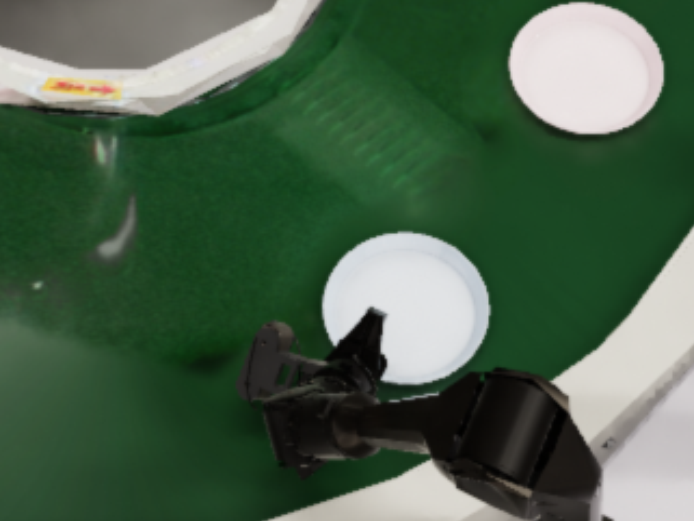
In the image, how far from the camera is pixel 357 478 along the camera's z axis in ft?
5.067

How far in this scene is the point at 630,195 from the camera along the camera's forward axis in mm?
1697

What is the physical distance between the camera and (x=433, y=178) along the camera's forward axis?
1.704m

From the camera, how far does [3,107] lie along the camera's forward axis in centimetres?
173.9

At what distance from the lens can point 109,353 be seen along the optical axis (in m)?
1.604

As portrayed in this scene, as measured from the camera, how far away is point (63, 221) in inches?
65.89

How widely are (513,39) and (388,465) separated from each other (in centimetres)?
55.4

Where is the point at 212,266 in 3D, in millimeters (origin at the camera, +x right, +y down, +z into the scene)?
(-148, 7, 1651)

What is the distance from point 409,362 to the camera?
1.599 m

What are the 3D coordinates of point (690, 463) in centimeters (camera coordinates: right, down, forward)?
(36.3, 21.4, 156.3)

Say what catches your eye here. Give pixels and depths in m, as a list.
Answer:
- pale pink plate (576, 44): 1.782 m

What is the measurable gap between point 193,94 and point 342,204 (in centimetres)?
21.8

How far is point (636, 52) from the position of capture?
1778 millimetres
